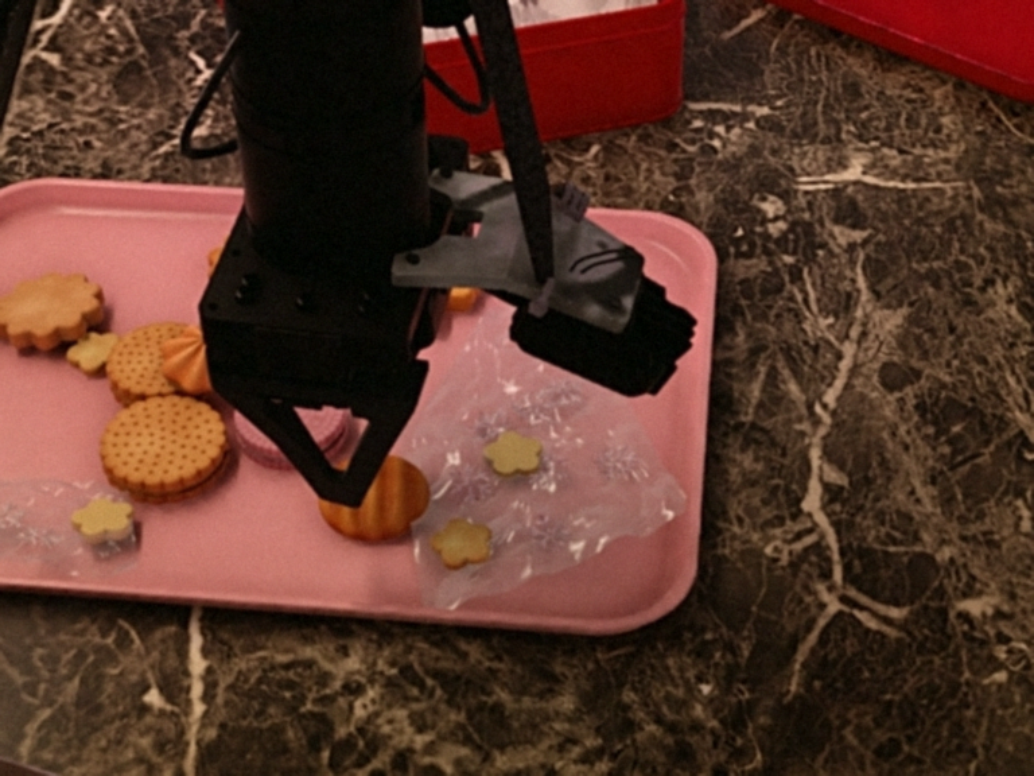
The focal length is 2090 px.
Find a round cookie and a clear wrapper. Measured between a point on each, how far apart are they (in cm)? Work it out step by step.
Round cookie: at (146, 438), depth ≈ 75.5 cm
Clear wrapper: at (32, 522), depth ≈ 73.0 cm
Difference in the image plane ≈ 4.5 cm
Depth difference = 75.5 − 73.0 = 2.5 cm
Distance = √(difference in the image plane² + depth difference²) = √(4.5² + 2.5²) = 5.1 cm
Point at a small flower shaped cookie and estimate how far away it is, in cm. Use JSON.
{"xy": [459, 532], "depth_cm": 72.7}
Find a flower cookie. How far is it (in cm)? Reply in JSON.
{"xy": [41, 324], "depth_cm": 80.0}
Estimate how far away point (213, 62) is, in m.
0.952
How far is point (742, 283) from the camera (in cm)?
83.3
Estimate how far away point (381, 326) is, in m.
0.622
